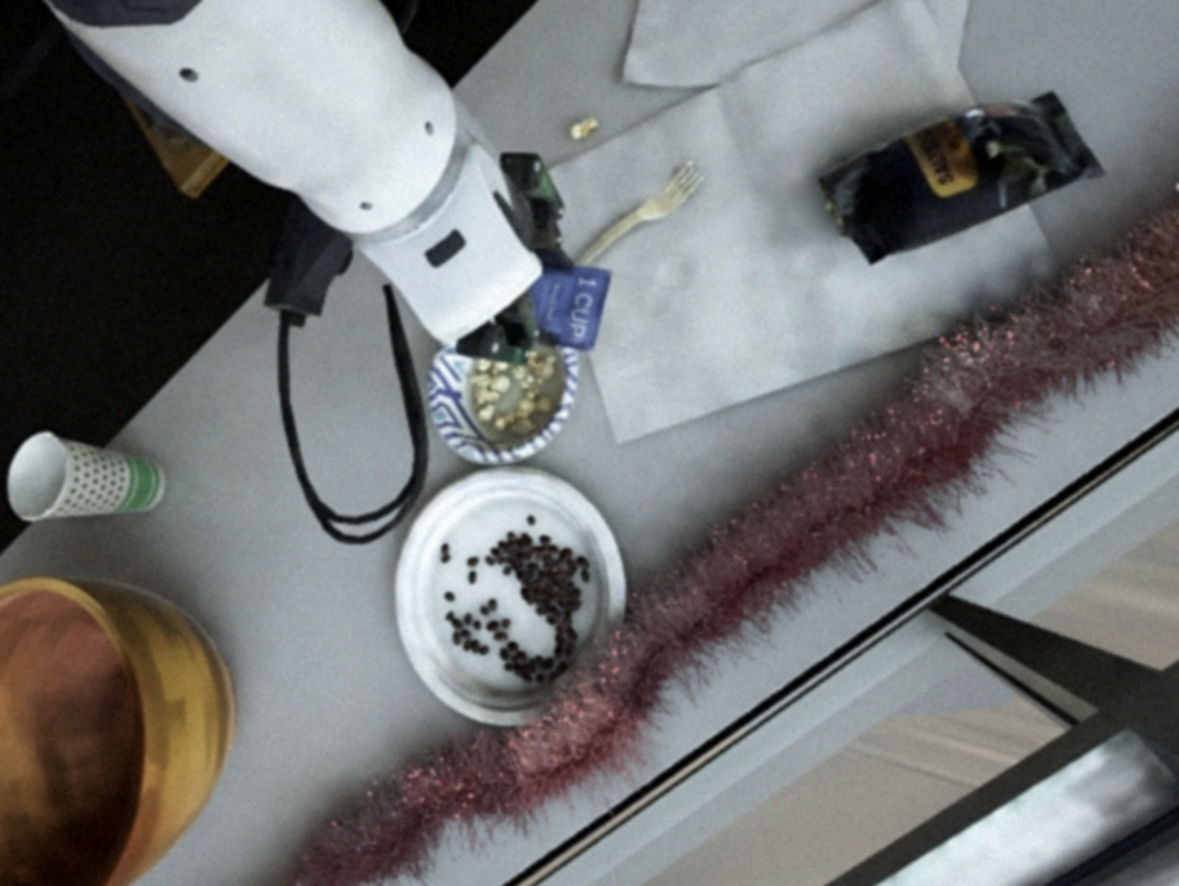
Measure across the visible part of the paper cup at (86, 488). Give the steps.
Physical span ≈ 7.4 cm
Endpoints: (86, 444), (86, 515)
Apparent span = 515 − 444 = 71 px
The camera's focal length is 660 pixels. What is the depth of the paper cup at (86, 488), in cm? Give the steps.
Depth = focal length × physical span ÷ apparent span = 660 × 7.4 ÷ 71 = 68.8 cm
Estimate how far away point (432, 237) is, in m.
0.315
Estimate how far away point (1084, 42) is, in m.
0.498
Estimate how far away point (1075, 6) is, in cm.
50.4
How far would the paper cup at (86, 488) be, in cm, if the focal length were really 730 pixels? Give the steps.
Depth = focal length × physical span ÷ apparent span = 730 × 7.4 ÷ 71 = 76.1 cm
